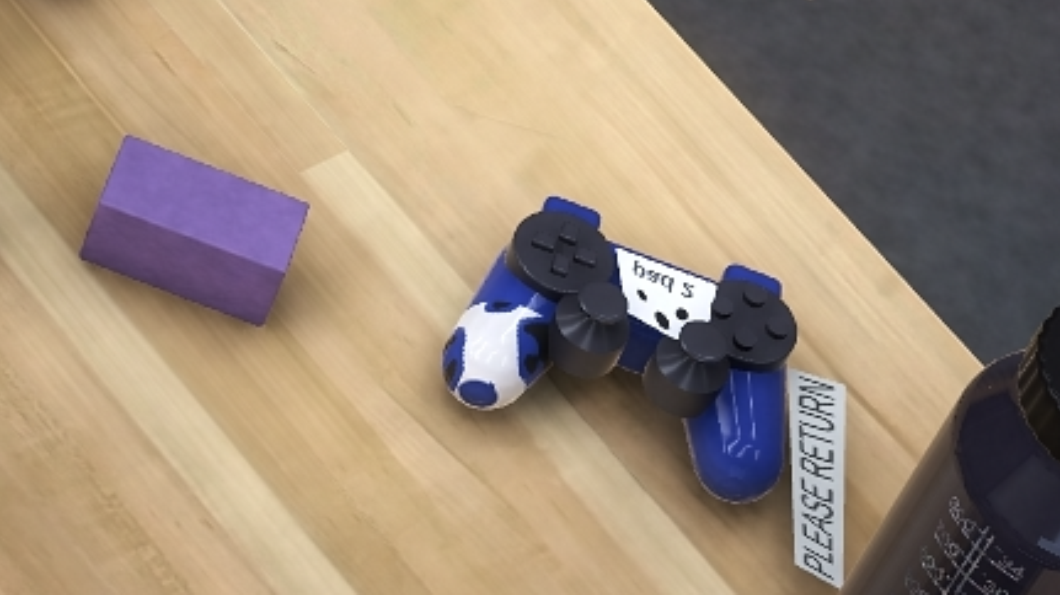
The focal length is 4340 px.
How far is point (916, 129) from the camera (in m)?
3.254
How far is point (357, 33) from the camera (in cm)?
176.8
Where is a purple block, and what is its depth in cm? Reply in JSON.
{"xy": [166, 193], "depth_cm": 163.4}
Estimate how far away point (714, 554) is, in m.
1.649
